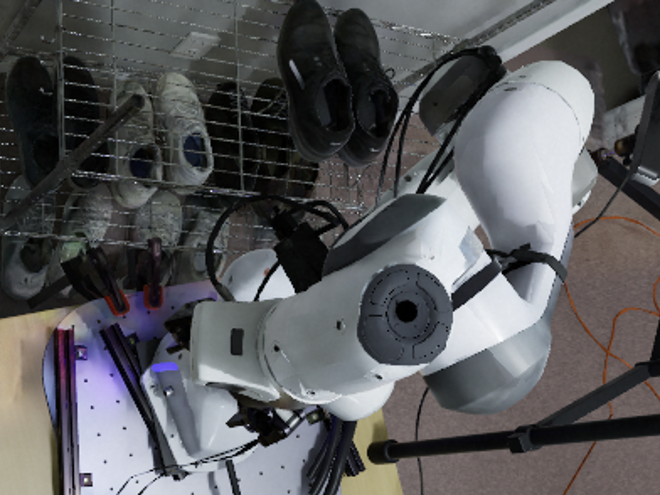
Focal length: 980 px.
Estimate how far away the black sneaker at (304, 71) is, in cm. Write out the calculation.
Real span ≈ 28.9 cm
Endpoints: (286, 14), (332, 156)
Apparent span = √((332 − 286)² + (156 − 14)²) = 149 px
Depth = focal length × real span ÷ apparent span = 980 × 28.9 ÷ 149 = 190.1 cm
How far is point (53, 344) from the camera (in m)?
1.414
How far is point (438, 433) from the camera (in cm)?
266.5
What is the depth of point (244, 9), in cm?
201.5
